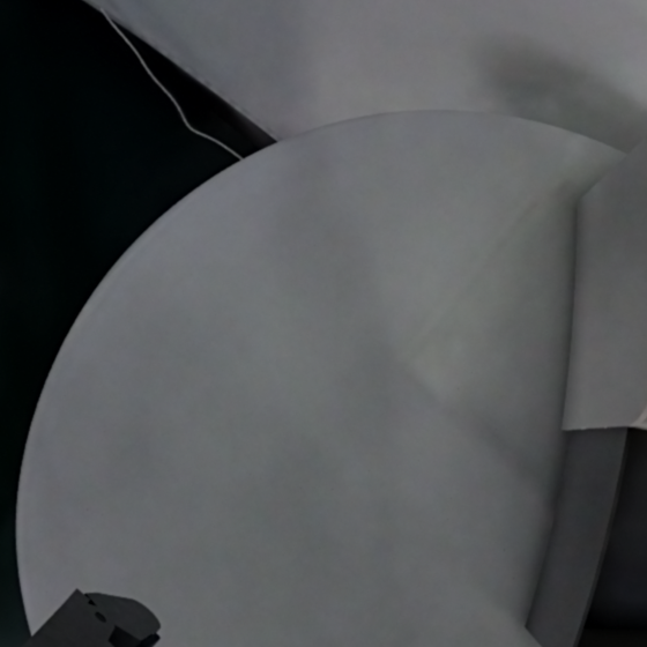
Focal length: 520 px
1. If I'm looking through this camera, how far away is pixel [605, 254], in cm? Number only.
24.6
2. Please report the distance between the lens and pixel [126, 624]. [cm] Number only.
12.7
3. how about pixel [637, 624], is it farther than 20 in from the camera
No.
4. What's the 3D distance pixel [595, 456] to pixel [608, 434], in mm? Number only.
14
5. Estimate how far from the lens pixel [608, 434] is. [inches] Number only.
8.5
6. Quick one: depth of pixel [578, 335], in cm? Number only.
26.6
